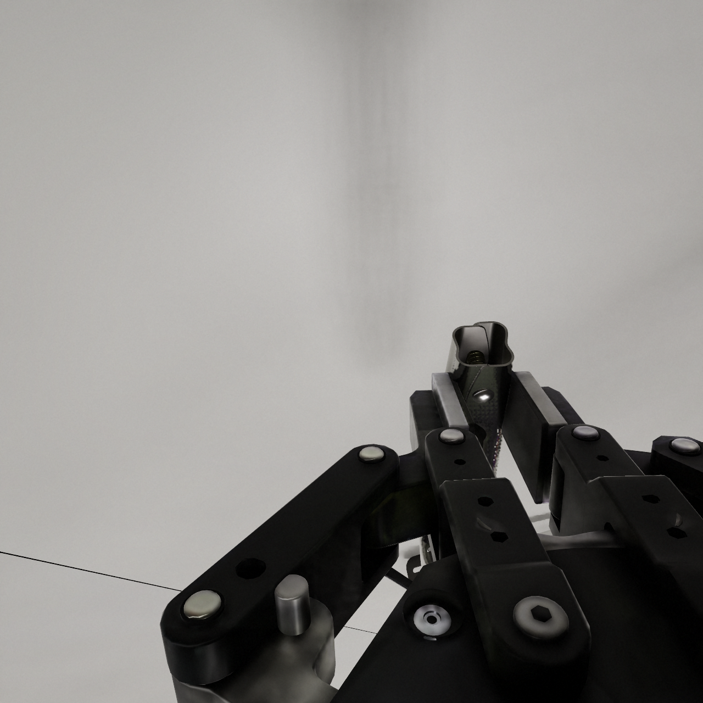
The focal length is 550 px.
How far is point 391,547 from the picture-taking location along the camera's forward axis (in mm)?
121

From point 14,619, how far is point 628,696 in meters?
0.664

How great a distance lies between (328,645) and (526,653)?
0.111ft

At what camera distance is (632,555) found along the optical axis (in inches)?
3.35

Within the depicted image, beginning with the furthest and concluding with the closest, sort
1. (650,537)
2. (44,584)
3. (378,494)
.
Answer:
(44,584), (378,494), (650,537)

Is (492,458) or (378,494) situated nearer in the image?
(378,494)

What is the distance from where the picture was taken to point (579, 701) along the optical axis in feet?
0.215

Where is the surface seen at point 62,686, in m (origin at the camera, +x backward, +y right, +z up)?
(-0.766, -0.403, -0.466)

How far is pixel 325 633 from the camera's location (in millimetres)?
84

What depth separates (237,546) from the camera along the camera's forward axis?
0.301ft

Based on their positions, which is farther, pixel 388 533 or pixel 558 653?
pixel 388 533

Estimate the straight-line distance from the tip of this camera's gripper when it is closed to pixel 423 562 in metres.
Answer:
0.113

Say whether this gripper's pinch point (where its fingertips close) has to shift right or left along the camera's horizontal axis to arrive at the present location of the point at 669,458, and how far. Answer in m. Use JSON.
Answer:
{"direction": "right", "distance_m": 0.026}

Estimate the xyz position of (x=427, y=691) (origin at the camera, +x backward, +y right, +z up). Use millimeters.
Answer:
(-68, 9, -42)

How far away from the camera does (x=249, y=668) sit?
0.259 feet

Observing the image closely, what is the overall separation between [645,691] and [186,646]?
5.8cm

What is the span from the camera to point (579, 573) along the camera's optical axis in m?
0.086

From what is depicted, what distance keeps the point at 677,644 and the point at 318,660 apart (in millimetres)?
49

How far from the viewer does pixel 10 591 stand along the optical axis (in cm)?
51.0

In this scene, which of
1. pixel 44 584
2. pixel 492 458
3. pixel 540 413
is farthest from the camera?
pixel 44 584

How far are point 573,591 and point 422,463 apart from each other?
46mm

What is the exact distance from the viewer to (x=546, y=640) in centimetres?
6.3

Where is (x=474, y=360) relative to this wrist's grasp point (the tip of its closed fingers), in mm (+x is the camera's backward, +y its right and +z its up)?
(5, -2, 14)

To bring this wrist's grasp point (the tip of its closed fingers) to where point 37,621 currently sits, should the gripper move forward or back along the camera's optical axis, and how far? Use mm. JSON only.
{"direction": "forward", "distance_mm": 406}

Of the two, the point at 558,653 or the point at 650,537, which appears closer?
the point at 558,653

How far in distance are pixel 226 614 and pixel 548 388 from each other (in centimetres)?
11.3

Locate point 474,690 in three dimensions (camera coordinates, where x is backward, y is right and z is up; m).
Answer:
(-0.068, 0.015, -0.042)
